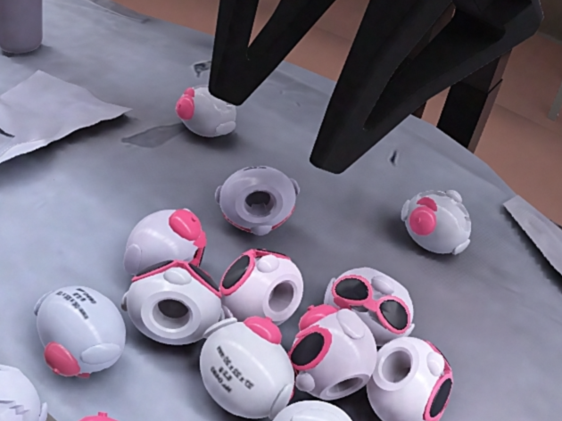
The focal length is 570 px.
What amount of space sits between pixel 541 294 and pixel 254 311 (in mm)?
121

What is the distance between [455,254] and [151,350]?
0.384ft

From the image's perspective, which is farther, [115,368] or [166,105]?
[166,105]

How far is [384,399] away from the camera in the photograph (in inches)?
5.51

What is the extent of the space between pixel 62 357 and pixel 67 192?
88 mm

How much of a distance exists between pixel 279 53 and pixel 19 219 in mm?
106

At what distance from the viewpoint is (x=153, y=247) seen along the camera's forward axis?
0.537ft

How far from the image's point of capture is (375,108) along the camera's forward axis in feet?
0.498

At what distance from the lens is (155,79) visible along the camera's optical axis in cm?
28.5

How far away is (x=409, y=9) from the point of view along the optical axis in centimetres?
11.8

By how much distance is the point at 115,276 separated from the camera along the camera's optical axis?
0.176 meters

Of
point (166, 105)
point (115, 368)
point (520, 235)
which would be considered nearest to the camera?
point (115, 368)

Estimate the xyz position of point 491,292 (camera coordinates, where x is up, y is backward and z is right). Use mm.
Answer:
(-30, -203, 79)

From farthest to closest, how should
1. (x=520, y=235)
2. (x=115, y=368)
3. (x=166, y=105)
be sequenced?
1. (x=166, y=105)
2. (x=520, y=235)
3. (x=115, y=368)

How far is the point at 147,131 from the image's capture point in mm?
245

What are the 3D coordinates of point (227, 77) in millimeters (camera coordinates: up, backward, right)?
(40, -167, -16)

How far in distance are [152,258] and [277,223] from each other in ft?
0.167

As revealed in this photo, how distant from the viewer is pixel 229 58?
0.163 m

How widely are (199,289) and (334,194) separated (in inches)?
3.82

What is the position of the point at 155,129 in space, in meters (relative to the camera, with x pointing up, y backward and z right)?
(0.036, -0.247, -0.055)

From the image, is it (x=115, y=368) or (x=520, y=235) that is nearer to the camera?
(x=115, y=368)

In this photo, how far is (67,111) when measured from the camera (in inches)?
9.62
